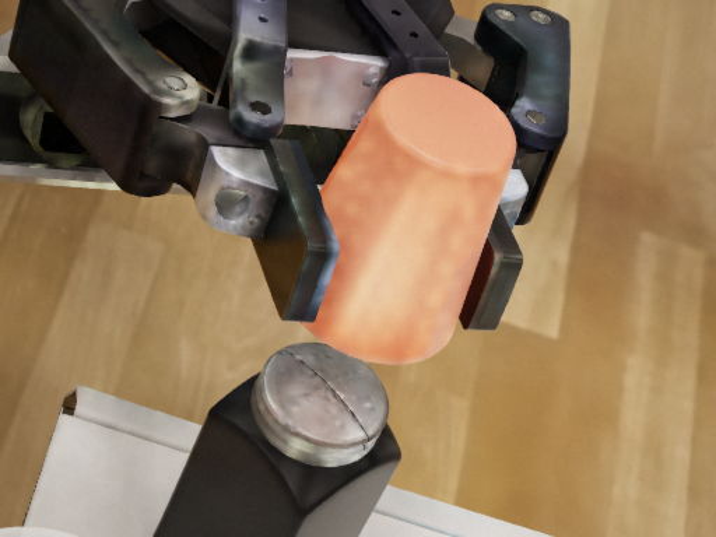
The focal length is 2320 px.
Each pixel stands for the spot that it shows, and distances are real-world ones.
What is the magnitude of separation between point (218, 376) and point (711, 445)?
181 millimetres

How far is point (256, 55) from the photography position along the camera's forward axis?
20.35 inches

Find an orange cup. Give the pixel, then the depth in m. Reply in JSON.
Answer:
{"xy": [406, 302], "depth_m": 0.482}

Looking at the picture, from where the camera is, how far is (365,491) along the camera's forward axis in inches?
21.39

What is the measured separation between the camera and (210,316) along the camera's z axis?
79.2cm

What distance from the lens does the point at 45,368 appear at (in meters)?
0.752

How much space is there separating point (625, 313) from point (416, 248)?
0.397 m

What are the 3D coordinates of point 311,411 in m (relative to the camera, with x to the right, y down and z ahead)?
(-0.011, 0.032, 0.523)

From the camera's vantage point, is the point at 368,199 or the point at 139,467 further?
the point at 139,467

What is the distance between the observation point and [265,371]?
529mm

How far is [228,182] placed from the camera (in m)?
0.491

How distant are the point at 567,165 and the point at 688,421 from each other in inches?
5.13

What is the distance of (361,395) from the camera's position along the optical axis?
531 millimetres

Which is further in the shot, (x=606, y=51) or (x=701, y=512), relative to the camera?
(x=606, y=51)

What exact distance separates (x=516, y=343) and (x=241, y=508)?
303mm

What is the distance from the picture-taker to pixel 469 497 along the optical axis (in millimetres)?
770

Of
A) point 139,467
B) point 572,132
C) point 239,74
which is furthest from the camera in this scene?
point 572,132

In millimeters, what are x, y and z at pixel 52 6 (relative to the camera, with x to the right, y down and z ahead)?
(-68, -58, 517)
